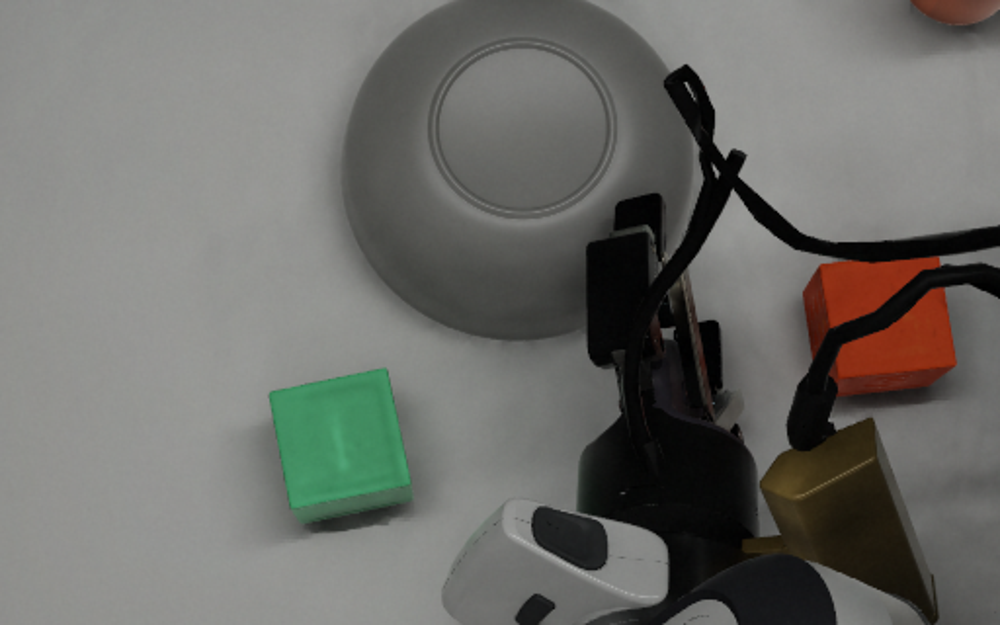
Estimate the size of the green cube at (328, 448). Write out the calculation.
Real span ≈ 5.5 cm
Endpoints: (281, 458), (401, 433)
Span in pixels = √((401 - 281)² + (458 - 433)²) = 123 px
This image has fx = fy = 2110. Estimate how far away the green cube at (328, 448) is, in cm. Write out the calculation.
Depth = focal length × real span / span in pixels = 2110 × 5.5 / 123 = 94.3 cm
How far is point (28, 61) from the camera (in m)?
1.036
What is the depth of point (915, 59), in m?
1.041
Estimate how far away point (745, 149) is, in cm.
103.0
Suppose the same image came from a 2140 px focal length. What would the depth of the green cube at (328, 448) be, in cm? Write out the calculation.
Depth = focal length × real span / span in pixels = 2140 × 5.5 / 123 = 95.7 cm
